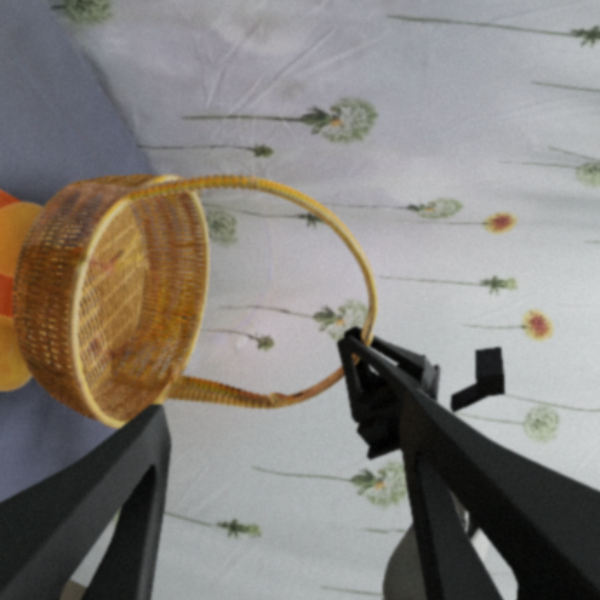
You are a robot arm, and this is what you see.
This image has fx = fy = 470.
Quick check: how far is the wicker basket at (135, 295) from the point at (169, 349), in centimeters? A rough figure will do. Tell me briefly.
7 cm or so.

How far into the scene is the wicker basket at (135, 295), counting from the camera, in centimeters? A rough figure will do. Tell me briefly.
Somewhere near 52 cm.

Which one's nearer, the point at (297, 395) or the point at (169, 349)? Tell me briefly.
Going with the point at (297, 395).

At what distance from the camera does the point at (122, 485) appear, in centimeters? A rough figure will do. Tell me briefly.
I'd say 8 cm.

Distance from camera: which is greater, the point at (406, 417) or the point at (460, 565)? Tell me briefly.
The point at (406, 417) is the more distant one.

